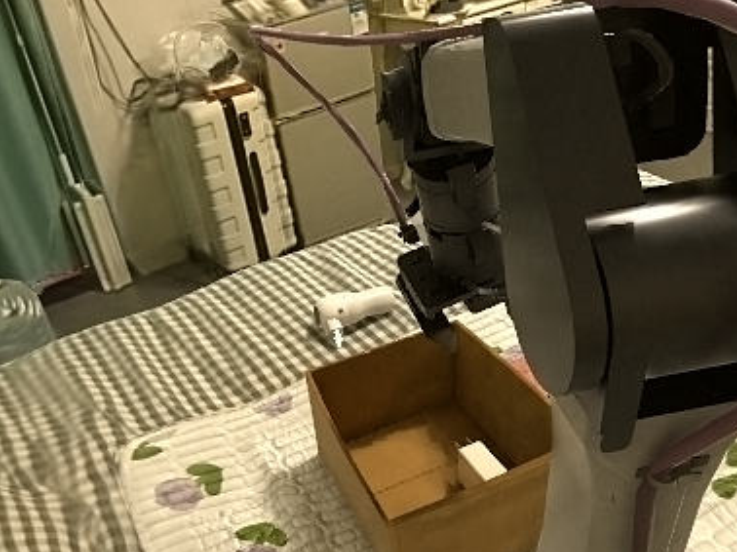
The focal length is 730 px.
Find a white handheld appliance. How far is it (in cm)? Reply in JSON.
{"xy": [379, 297], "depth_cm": 95.0}
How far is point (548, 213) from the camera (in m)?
0.213
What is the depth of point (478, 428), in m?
0.800
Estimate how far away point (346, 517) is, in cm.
72.6
